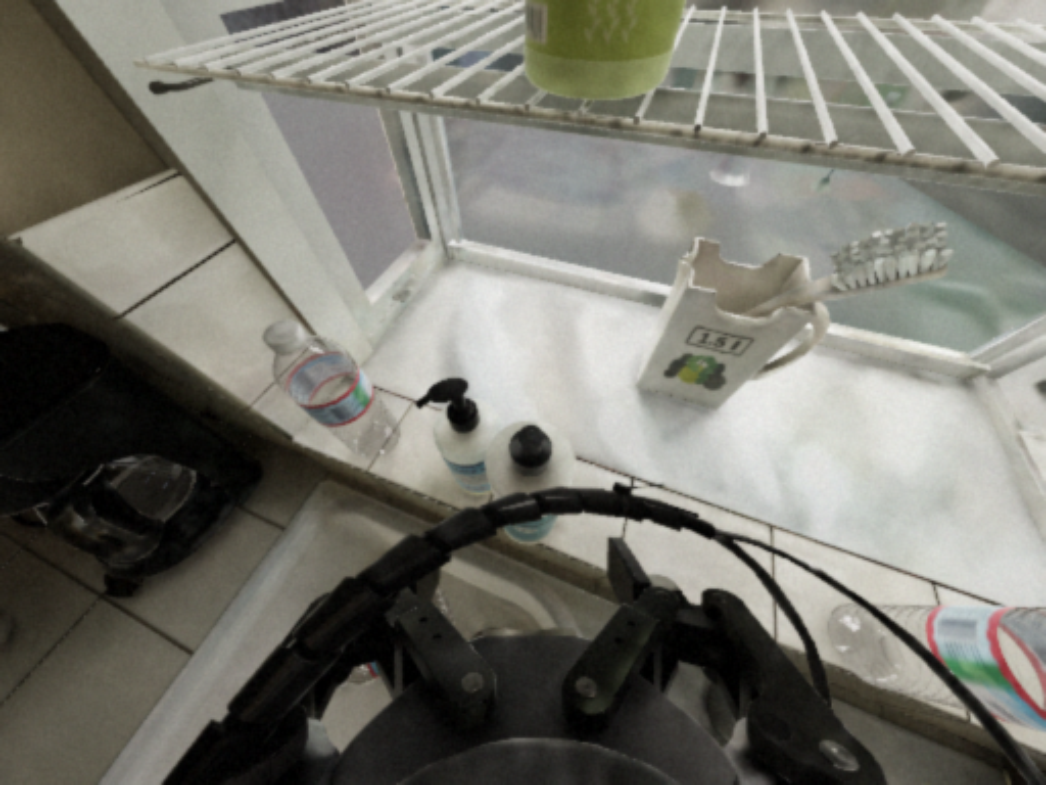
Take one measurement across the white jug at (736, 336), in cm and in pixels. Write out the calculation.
True size ~ 18.0 cm
Edges: (715, 410), (757, 265)
Size in the image = sqrt((757 - 715)**2 + (410 - 265)**2) = 151 px
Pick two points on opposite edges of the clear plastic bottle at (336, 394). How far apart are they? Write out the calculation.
True size ~ 6.7 cm
Edges: (314, 421), (359, 368)
Size in the image = sqrt((359 - 314)**2 + (421 - 368)**2) = 70 px
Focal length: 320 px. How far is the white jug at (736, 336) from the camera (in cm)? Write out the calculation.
Depth = focal length * true size / size in the image = 320 * 18.0 / 151 = 38.1 cm
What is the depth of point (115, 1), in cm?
19.1
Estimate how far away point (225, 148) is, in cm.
25.9
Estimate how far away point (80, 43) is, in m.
0.189
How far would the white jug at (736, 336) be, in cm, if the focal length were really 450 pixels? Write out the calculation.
Depth = focal length * true size / size in the image = 450 * 18.0 / 151 = 53.6 cm
